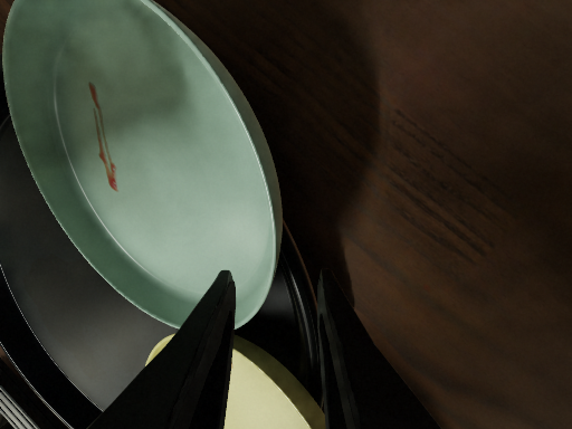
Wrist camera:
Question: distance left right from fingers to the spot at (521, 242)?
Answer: The side offset from the fingertips to the spot at (521, 242) works out to 106 millimeters right.

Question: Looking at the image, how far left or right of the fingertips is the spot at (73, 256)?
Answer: The TCP must translate sideways to align with the spot at (73, 256), by 176 millimeters left.

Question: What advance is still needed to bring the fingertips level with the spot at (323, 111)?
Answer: Along the tool axis, the spot at (323, 111) sits beyond the tool tip by 79 millimeters.

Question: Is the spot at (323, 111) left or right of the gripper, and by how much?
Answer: Relative to the jaws, the side-to-side position of the spot at (323, 111) is 21 millimeters right.

